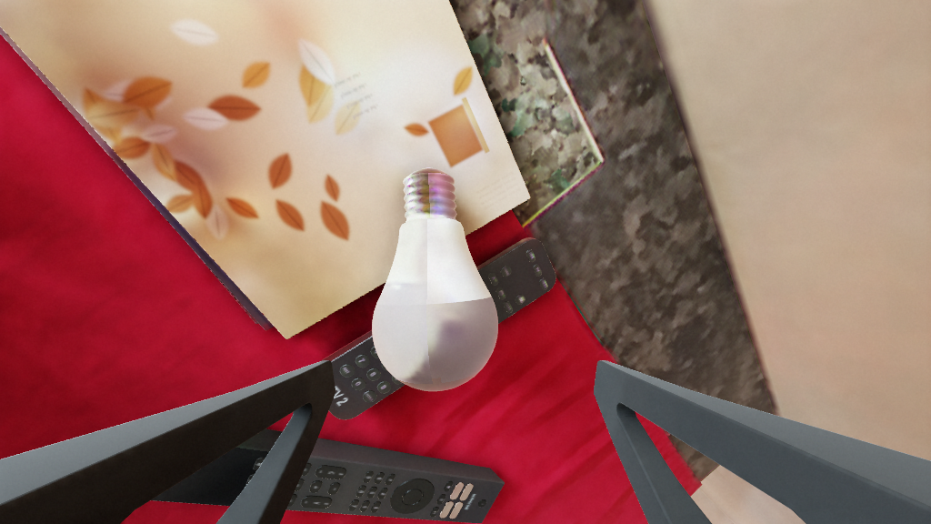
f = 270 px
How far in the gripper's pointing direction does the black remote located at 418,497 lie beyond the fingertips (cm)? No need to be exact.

6

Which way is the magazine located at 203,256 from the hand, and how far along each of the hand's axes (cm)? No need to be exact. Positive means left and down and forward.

(+13, -3, +5)

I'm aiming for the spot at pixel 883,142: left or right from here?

right

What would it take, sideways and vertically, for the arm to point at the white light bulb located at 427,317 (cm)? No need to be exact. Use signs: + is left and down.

(+1, -2)

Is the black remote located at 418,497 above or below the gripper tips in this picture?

below

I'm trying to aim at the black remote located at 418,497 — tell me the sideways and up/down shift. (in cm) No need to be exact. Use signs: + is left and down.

(+3, +15)

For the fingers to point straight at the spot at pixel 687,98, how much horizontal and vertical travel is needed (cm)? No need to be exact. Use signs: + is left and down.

(-15, -13)

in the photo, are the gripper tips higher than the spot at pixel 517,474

yes

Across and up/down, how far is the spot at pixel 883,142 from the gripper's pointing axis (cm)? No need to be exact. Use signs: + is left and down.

(-19, -9)

